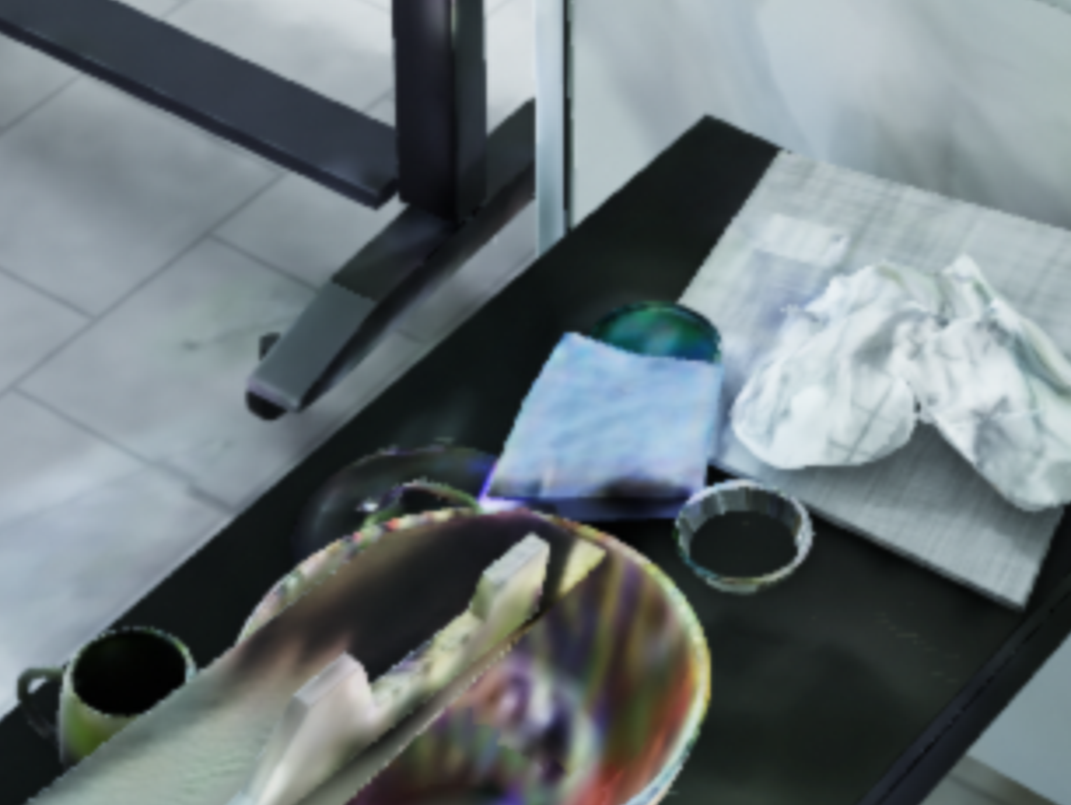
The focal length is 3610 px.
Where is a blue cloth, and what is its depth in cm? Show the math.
Position in the image: (628, 439)
Opposite edges: (518, 415), (706, 455)
Size in the image = sqrt((706 - 518)^2 + (455 - 415)^2) = 192 px
True size: about 13.9 cm
Depth = focal length * true size / size in the image = 3610 * 13.9 / 192 = 261.3 cm
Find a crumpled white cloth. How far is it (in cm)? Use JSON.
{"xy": [1055, 418], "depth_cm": 256.0}
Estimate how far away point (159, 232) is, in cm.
393.9
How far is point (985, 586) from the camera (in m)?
2.482
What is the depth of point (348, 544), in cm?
230.3
